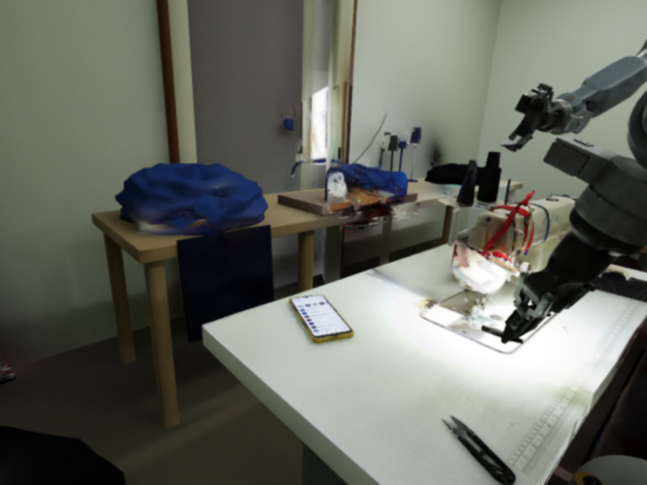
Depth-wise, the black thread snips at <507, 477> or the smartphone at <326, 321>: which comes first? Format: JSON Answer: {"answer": "black thread snips"}
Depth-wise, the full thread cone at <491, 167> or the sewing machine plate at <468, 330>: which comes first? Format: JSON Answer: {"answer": "sewing machine plate"}
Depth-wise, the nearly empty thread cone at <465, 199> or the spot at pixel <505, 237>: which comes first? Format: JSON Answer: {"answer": "spot at pixel <505, 237>"}
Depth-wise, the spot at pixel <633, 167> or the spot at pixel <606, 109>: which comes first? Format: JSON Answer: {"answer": "spot at pixel <633, 167>"}
